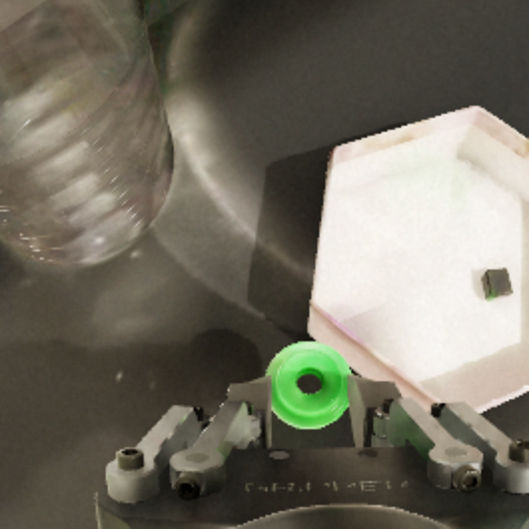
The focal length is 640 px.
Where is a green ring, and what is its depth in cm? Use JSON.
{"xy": [322, 404], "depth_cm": 22.5}
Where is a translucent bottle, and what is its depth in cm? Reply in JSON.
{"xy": [48, 26], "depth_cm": 18.3}
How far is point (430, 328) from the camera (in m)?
0.301
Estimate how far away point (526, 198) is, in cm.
32.4
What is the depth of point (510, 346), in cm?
29.7
